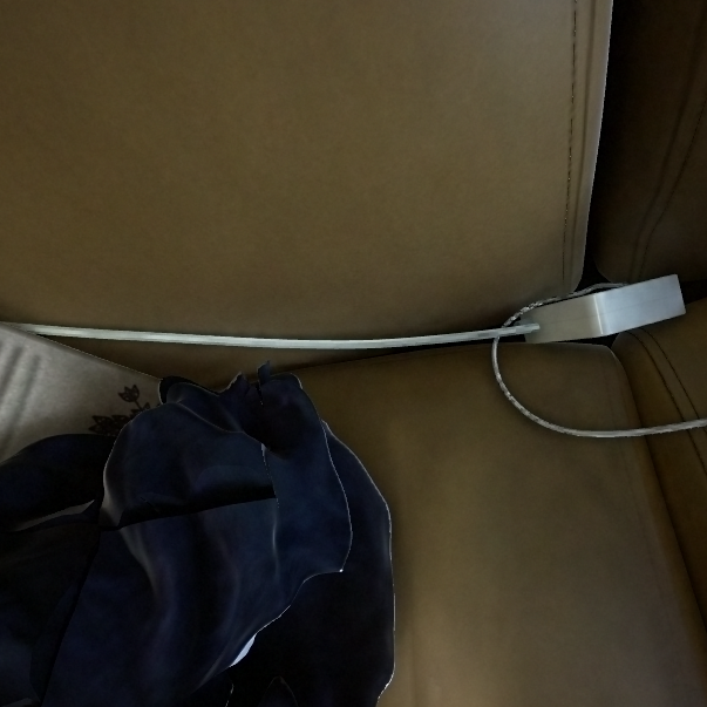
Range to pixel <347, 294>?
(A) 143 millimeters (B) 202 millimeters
(B)
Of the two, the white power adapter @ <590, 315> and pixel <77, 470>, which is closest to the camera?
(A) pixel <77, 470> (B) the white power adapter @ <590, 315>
(A)
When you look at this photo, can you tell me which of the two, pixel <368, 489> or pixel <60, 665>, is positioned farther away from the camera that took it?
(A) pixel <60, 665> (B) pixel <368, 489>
(B)
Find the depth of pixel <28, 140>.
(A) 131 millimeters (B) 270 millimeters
(A)
